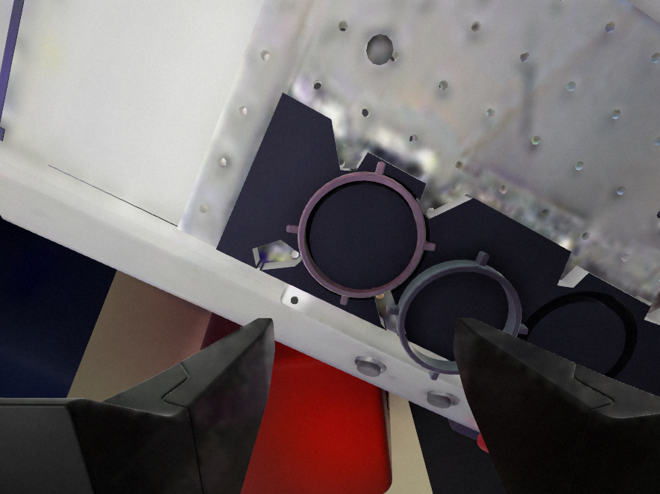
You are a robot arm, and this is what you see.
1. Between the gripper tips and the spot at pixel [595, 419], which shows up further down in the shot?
the spot at pixel [595, 419]
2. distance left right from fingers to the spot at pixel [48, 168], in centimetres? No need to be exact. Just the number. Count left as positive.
15
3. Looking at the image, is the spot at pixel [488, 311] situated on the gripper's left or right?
right
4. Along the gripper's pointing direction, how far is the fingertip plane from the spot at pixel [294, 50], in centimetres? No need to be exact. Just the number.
6
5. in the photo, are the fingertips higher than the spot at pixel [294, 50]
no
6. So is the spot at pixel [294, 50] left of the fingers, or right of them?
left
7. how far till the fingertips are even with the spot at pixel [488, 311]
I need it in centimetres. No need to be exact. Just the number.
5
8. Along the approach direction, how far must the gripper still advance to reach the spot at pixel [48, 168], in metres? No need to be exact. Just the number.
0.10
